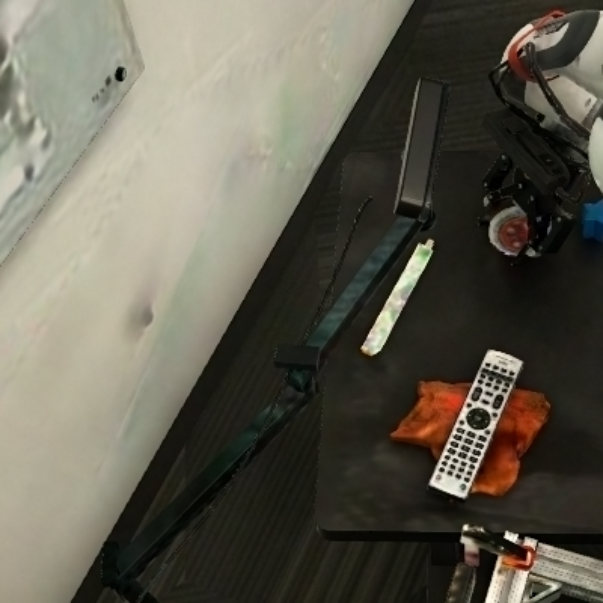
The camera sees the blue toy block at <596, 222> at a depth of 1.51 m.
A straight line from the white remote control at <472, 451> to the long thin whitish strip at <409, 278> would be 0.29 m long.
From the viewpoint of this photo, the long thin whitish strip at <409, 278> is 1.52 m away.
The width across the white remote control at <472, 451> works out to 0.05 m.
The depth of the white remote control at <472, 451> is 1.32 m.
